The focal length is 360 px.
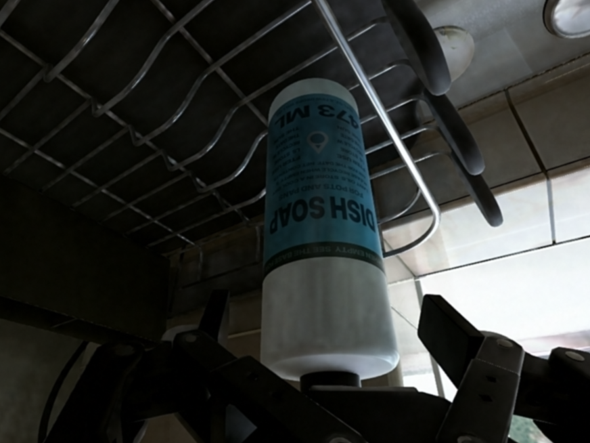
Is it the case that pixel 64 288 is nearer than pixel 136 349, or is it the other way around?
pixel 136 349

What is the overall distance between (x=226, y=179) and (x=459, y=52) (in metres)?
0.196

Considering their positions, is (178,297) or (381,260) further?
(178,297)

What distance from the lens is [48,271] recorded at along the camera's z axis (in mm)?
302

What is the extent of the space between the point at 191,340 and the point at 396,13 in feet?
0.458

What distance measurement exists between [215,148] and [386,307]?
0.223m

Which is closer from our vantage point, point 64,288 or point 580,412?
point 580,412

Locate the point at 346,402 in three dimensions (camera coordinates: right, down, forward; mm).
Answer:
(13, 46, 91)

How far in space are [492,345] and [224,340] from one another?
3.63 inches

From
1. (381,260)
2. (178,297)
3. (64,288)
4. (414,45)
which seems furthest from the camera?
(178,297)

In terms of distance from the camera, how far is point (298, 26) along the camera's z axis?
237mm

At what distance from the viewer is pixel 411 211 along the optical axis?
1.038 feet

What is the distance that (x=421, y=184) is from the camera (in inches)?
8.70

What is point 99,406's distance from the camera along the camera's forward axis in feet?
0.260

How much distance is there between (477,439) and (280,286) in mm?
99

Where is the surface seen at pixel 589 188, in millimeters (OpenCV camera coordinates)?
(217, -24, 277)

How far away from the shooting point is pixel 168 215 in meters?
0.405

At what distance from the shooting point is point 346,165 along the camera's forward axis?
0.195 m

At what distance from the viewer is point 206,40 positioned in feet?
0.799

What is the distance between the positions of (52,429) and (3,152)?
34.4 centimetres

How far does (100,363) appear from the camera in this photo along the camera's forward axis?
9.4 cm

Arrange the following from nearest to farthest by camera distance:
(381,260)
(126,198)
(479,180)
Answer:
(381,260), (479,180), (126,198)

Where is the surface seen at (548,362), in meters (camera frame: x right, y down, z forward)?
(0.080, 0.044, 0.116)
